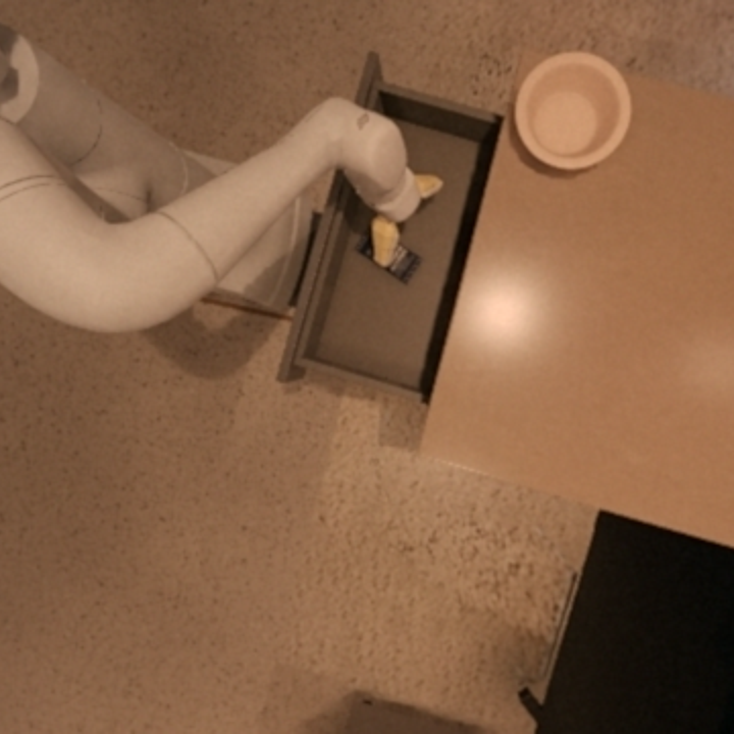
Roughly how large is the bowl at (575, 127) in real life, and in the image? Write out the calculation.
True size ≈ 15.9 cm
Edges: (572, 53), (572, 169)
Size in pixels = 169 − 53 = 116 px
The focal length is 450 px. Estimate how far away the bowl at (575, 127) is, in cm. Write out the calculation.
Depth = focal length × true size / size in pixels = 450 × 15.9 / 116 = 61.7 cm
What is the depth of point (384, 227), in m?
0.767
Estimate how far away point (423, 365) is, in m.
0.897
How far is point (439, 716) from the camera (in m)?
1.639
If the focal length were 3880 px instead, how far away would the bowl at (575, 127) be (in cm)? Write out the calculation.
Depth = focal length × true size / size in pixels = 3880 × 15.9 / 116 = 531.8 cm
